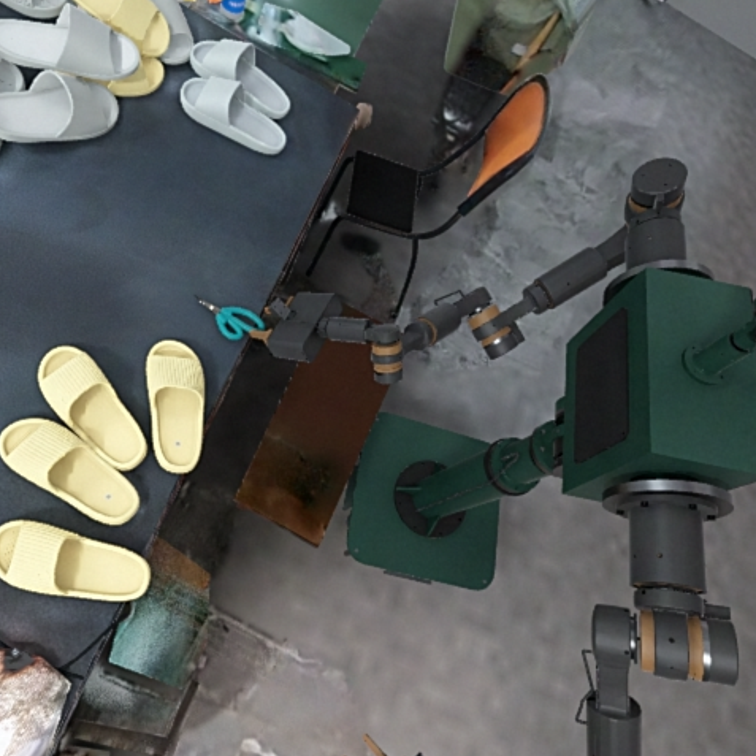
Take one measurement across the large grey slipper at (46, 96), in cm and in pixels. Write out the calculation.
True size: about 13.2 cm
Edge pixels: (45, 70), (49, 140)
Size in pixels = sqrt((49 - 45)^2 + (140 - 70)^2) = 70 px
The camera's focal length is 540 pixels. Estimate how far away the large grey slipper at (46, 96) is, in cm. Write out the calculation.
Distance from the camera = focal length * true size / size in pixels = 540 * 13.2 / 70 = 101.8 cm
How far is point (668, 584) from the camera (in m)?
0.76
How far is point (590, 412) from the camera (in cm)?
91.8
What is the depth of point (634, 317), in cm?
85.0
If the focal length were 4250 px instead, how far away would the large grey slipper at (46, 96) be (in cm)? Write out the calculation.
Distance from the camera = focal length * true size / size in pixels = 4250 * 13.2 / 70 = 801.4 cm
